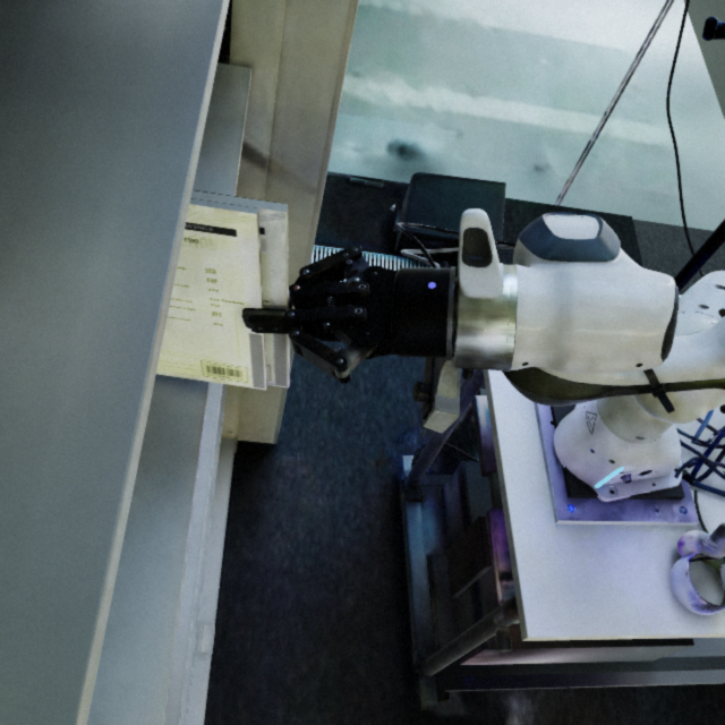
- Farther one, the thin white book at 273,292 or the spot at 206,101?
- the thin white book at 273,292
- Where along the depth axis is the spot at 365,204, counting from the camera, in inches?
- about 102.6 inches
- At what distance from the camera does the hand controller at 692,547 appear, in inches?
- about 48.7 inches
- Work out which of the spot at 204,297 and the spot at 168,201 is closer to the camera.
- the spot at 168,201
